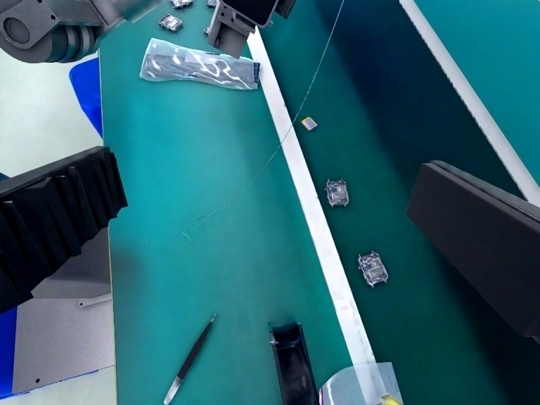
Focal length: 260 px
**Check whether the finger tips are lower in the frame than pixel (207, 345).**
No.

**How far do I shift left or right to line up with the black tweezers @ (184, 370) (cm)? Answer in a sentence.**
In the left-right direction, the black tweezers @ (184, 370) is displaced from the claw by 13.0 centimetres left.

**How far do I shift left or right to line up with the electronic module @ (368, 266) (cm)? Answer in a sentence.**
In the left-right direction, the electronic module @ (368, 266) is displaced from the claw by 16.8 centimetres right.

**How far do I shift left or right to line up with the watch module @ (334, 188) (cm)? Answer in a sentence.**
In the left-right direction, the watch module @ (334, 188) is displaced from the claw by 12.0 centimetres right.

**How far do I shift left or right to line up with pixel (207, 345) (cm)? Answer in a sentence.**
In the left-right direction, pixel (207, 345) is displaced from the claw by 10.1 centimetres left.

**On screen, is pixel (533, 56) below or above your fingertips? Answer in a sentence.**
In the image, pixel (533, 56) is above the fingertips.

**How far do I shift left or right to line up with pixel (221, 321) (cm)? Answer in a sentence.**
In the left-right direction, pixel (221, 321) is displaced from the claw by 8.2 centimetres left.

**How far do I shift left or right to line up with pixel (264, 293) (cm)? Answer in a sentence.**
In the left-right direction, pixel (264, 293) is displaced from the claw by 1.2 centimetres left.

